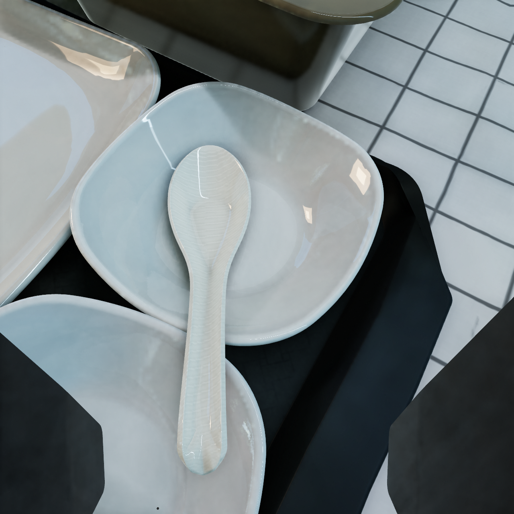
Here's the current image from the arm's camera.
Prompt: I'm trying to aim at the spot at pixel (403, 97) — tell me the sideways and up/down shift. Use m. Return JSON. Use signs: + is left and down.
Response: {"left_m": -0.093, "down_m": -0.102}

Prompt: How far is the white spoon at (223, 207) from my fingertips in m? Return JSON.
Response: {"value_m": 0.170}

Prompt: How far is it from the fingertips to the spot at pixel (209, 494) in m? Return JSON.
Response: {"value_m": 0.104}

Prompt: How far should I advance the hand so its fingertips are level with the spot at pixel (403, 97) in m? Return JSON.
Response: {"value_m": 0.232}

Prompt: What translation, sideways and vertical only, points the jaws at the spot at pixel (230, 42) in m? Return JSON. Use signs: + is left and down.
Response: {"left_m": 0.012, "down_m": -0.121}

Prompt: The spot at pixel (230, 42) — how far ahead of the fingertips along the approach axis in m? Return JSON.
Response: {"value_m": 0.188}

